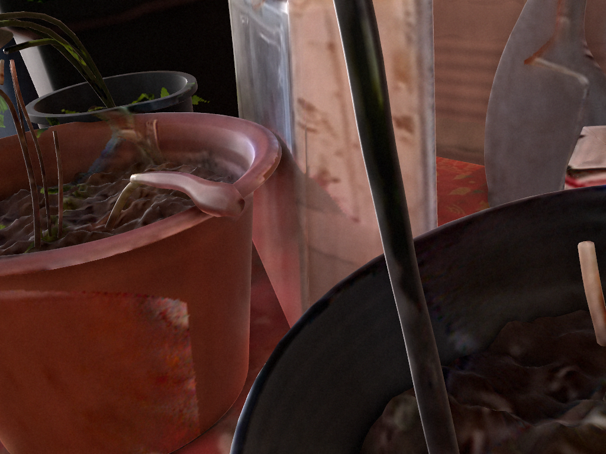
The spot at pixel (78, 12) is at a depth of 45.4 centimetres.
With the spot at pixel (90, 295) set to zero depth, the spot at pixel (77, 108) sits at 21.8 centimetres.
Relative to the camera, the spot at pixel (531, 438) sits at a depth of 12.6 centimetres.
The camera is separated from the potted plant at (103, 106) by 46.1 centimetres.
Relative to the camera, the spot at pixel (115, 171) sits at a depth of 36.6 centimetres.
Between the spot at pixel (72, 386) and the spot at pixel (563, 160), the lens is nearest to the spot at pixel (72, 386).
